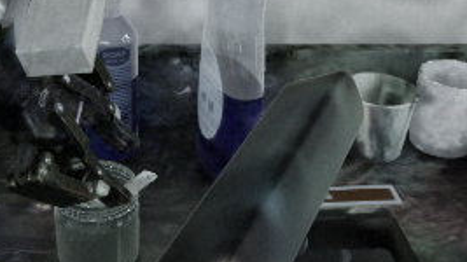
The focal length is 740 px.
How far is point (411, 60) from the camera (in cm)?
88.1
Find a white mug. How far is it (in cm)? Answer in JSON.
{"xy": [457, 93], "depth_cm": 80.5}
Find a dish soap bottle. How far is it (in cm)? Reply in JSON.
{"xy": [216, 147], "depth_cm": 77.1}
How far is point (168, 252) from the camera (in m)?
0.261
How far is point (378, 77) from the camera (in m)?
0.863
